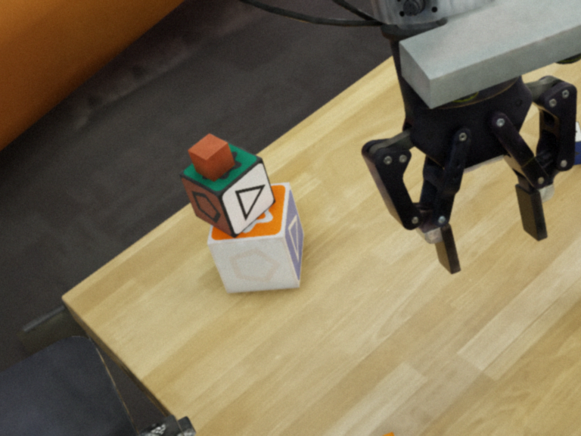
In this picture, how far from the camera is pixel column 107, row 195? 2.115 m
For this image, determine the depth of the large puzzle cube @ column 247, row 253. 0.743 m
Could you check which is nearer to the camera, pixel column 311, row 273 or pixel column 234, row 66? pixel column 311, row 273
Is it more than 0.39 m from the camera to pixel column 197, row 175? Answer yes or no. yes
Distance of the red cube @ column 213, row 157 from the lens? 0.697 m
